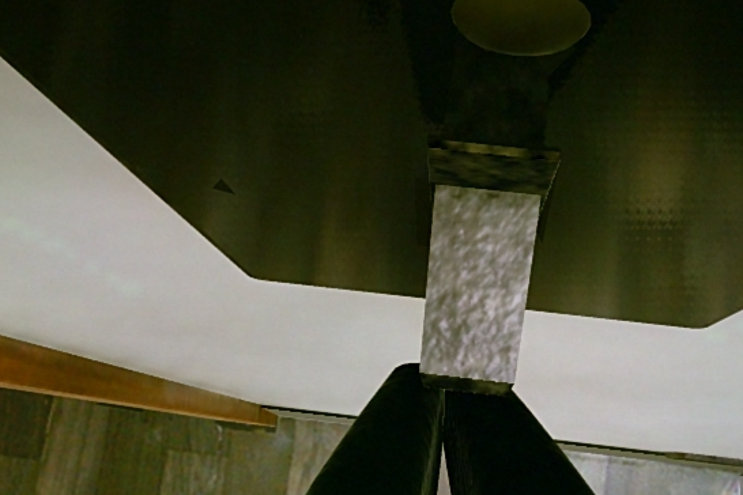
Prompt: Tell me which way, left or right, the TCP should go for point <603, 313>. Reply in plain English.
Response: Confirmed: right.

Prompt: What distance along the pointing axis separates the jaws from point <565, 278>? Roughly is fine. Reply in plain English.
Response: Something like 2 cm.

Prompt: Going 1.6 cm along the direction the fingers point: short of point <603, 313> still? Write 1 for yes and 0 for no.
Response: 1

